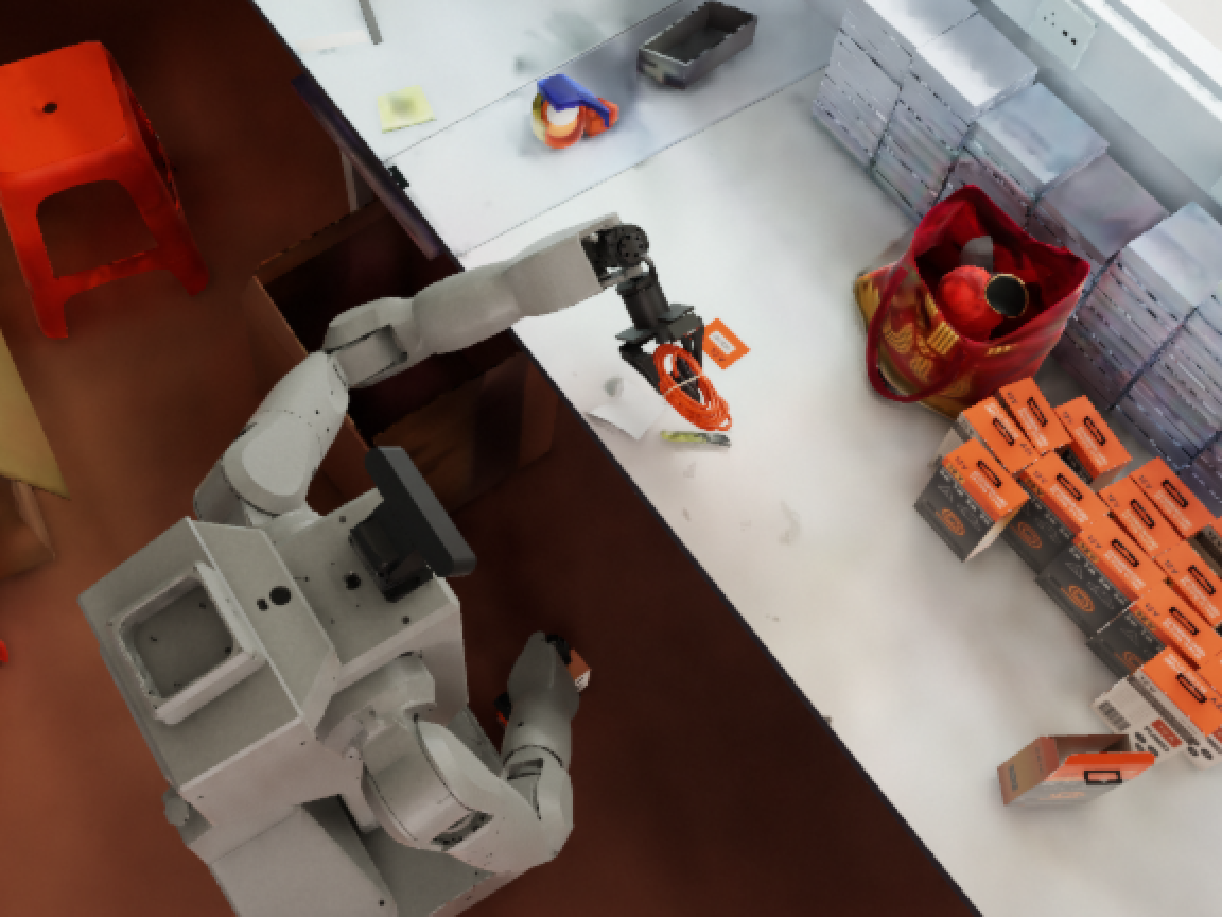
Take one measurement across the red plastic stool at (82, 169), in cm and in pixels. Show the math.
Real size ≈ 47.0 cm
Edge pixels: (45, 53), (117, 277)
Apparent size = sqrt((117 - 45)^2 + (277 - 53)^2) = 235 px
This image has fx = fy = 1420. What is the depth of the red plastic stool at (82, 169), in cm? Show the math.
Depth = focal length * real size / apparent size = 1420 * 47.0 / 235 = 284.0 cm
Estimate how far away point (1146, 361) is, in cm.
194.7
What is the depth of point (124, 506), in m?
2.936
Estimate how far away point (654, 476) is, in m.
2.078
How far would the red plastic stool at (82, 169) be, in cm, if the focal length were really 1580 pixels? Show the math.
Depth = focal length * real size / apparent size = 1580 * 47.0 / 235 = 316.0 cm
